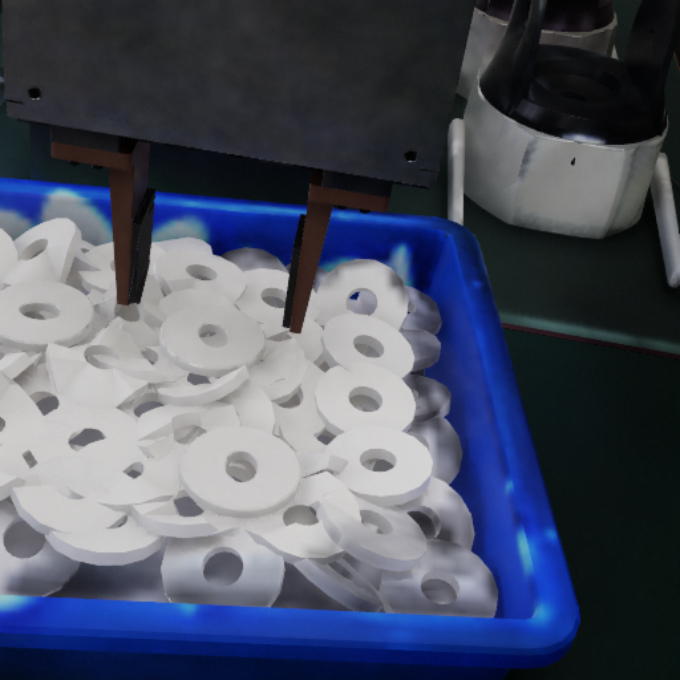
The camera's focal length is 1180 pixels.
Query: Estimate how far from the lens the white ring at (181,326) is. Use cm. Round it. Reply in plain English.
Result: It's roughly 48 cm from the lens.
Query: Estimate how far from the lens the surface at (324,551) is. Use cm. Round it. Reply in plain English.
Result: It's roughly 40 cm from the lens.
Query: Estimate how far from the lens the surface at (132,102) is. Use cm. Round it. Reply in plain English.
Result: It's roughly 38 cm from the lens.
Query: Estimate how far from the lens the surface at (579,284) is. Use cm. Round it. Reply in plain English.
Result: It's roughly 65 cm from the lens.
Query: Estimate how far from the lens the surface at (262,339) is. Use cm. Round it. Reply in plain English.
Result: It's roughly 48 cm from the lens.
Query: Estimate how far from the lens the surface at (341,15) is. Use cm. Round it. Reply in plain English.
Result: It's roughly 36 cm from the lens.
